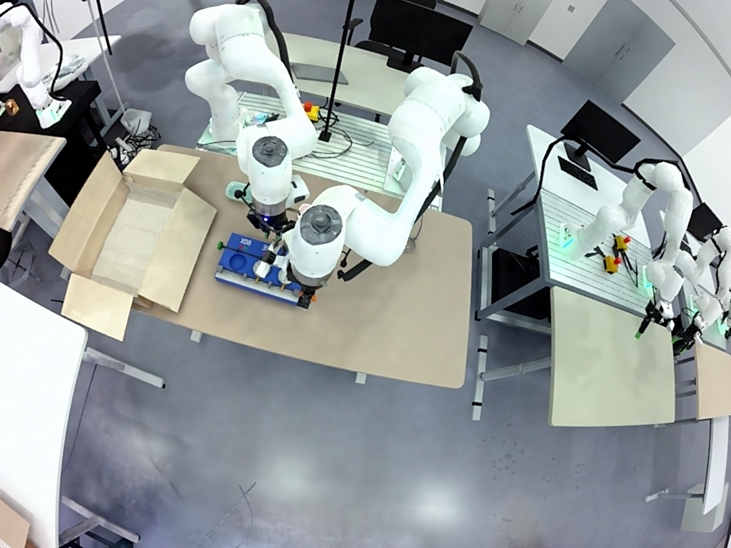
Distance from camera: which is greater, the surface at (552, 422) or the open cardboard box at (160, 170)? Use a full sentence.
Answer: Given the surface at (552, 422) and the open cardboard box at (160, 170), the farther one from the lens is the surface at (552, 422).
The surface at (165, 259) nearer to the lens than the surface at (547, 417)? (yes/no)
Answer: Yes
how far away is the surface at (40, 392) from the camera in this shot
(Unit: millimetres) Use a full sentence.
Answer: Along the camera's viewing axis, the surface at (40, 392) is 573 millimetres out.
Which sits in front relative to the camera, the surface at (456, 212) or the surface at (351, 451)? Use a full sentence.
Answer: From the camera's viewpoint, the closer of the surface at (456, 212) and the surface at (351, 451) is the surface at (351, 451).
